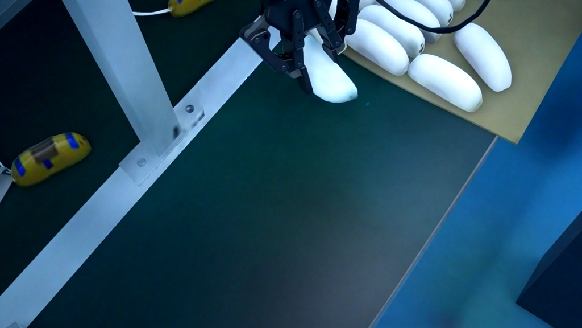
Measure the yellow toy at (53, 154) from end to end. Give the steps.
Actual size ≈ 9.5 cm
Edges: (12, 178), (85, 137)
Apparent size = √((85 - 12)² + (178 - 137)²) = 84 px
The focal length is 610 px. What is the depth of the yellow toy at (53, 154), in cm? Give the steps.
Depth = focal length · actual size / apparent size = 610 · 9.5 / 84 = 69.0 cm
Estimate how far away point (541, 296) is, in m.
1.232
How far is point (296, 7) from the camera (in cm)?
61.4
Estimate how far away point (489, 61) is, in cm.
71.3
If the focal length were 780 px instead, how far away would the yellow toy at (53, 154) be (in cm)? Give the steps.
Depth = focal length · actual size / apparent size = 780 · 9.5 / 84 = 88.2 cm
